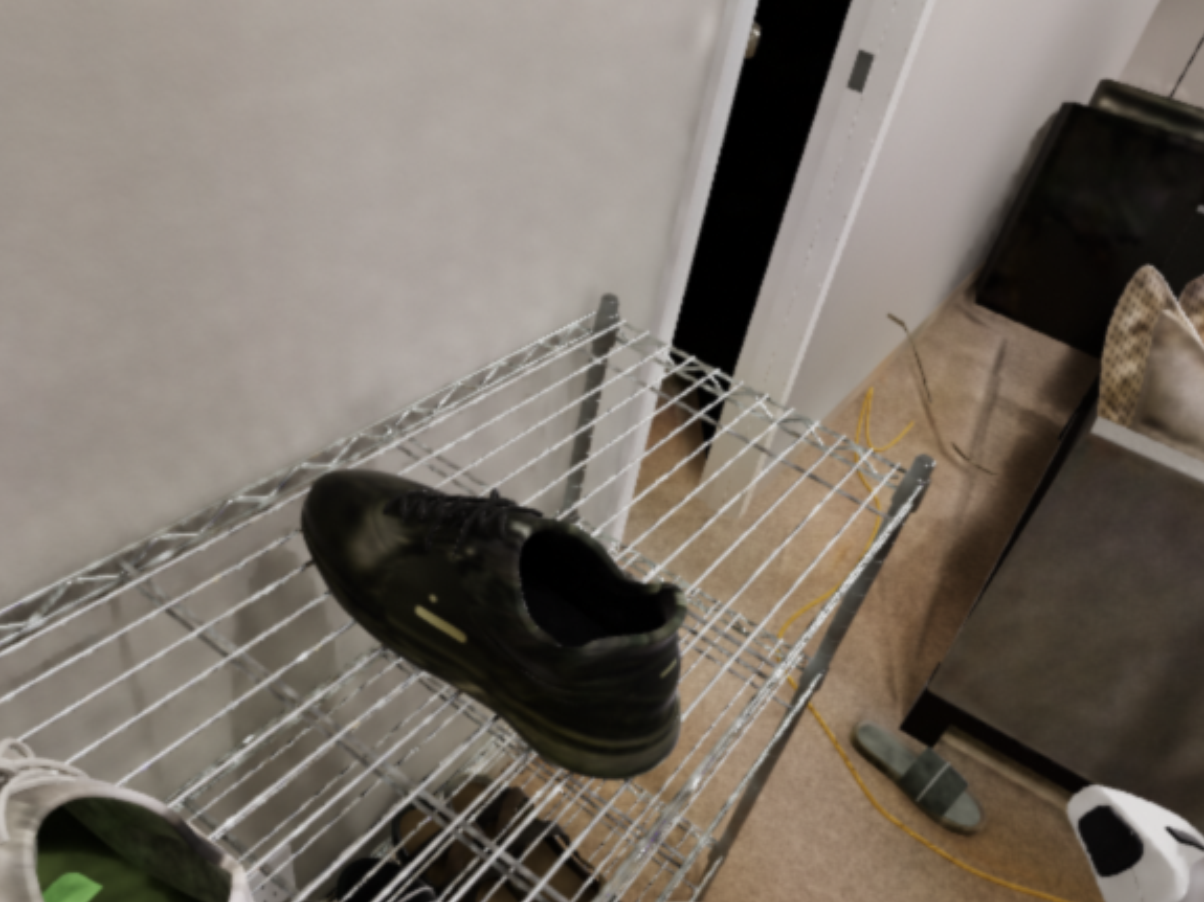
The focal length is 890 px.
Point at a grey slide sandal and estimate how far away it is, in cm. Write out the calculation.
Location: (920, 781)
Edge pixels: (861, 720), (981, 829)
Apparent size = √((981 − 861)² + (829 − 720)²) = 162 px
Real size ≈ 29.3 cm
Depth = focal length × real size ÷ apparent size = 890 × 29.3 ÷ 162 = 161.0 cm
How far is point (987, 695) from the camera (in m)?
1.649
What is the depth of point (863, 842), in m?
1.596
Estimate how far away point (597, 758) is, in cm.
52.1
